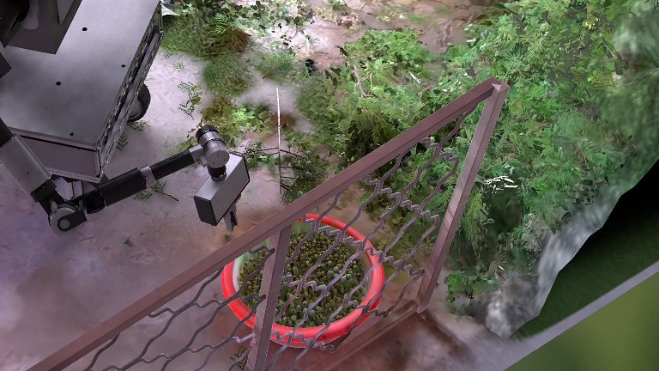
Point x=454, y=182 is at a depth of 4.02m.
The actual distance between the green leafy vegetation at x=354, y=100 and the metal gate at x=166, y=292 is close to 1.48m.
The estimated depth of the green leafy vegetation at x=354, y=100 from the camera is 4.26m.
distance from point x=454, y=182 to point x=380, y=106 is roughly 0.34m
